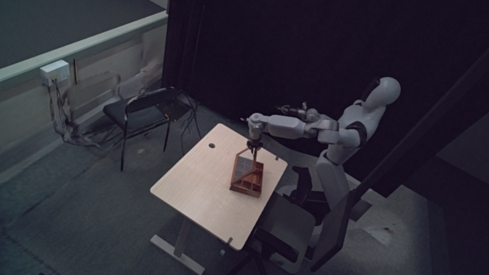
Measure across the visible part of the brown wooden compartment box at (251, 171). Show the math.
Physical span ≈ 20.7 cm
Opposite edges: (233, 168), (263, 174)
Apparent span = sqrt((263 - 233)^2 + (174 - 168)^2) = 31 px
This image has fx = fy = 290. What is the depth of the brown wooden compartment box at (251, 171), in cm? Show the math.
Depth = focal length * physical span / apparent span = 290 * 20.7 / 31 = 193.6 cm
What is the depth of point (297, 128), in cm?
139.1
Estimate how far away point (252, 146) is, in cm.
166.2
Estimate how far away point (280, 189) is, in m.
2.51
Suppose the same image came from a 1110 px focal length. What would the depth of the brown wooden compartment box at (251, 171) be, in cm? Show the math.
Depth = focal length * physical span / apparent span = 1110 * 20.7 / 31 = 741.2 cm
